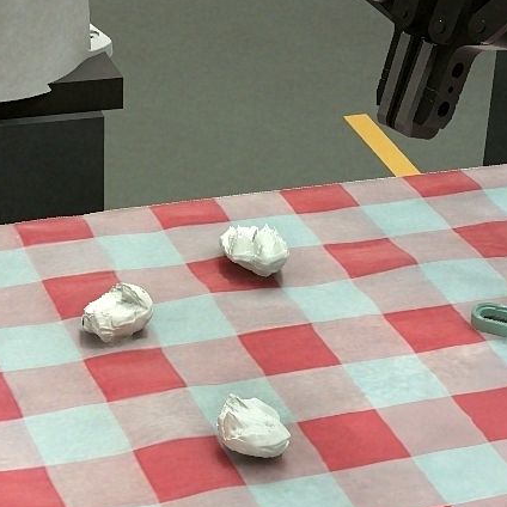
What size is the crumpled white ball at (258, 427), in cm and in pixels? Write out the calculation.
Actual size ≈ 3.4 cm
Edges: (217, 419), (290, 434)
Apparent size = √((290 − 217)² + (434 − 419)²) = 75 px
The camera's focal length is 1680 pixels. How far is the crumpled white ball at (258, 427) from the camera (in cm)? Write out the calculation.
Distance = focal length × actual size / apparent size = 1680 × 3.4 / 75 = 76.2 cm
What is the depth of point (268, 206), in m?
0.987
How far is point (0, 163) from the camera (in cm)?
108.5
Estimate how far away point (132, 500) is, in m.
0.729
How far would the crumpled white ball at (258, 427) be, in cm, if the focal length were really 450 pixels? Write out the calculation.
Distance = focal length × actual size / apparent size = 450 × 3.4 / 75 = 20.4 cm
